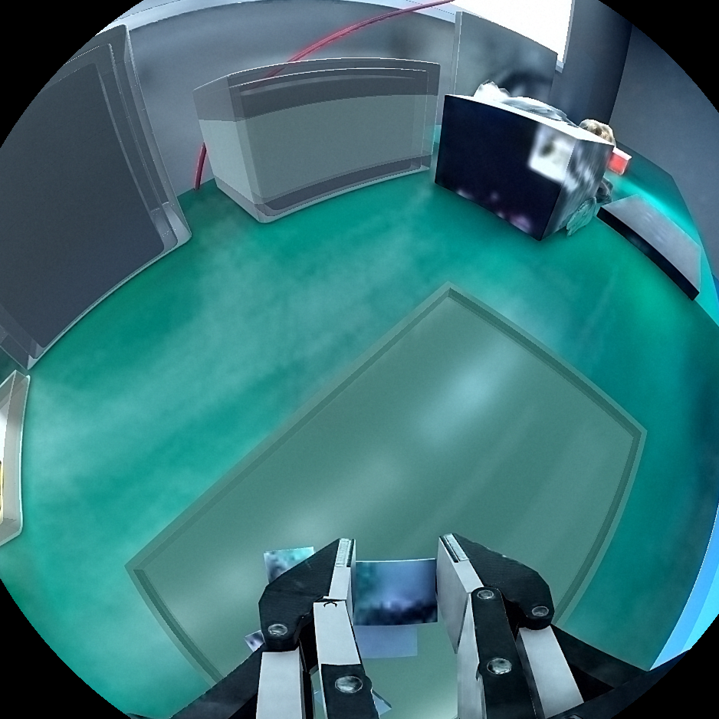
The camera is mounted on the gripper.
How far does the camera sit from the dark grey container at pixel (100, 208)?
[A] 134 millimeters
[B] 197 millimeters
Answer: B
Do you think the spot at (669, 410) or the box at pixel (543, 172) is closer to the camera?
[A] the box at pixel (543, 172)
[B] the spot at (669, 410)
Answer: B
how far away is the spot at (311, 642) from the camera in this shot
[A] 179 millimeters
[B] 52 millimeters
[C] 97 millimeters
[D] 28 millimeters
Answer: B
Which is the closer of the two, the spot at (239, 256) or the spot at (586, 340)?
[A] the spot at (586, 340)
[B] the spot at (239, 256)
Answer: A
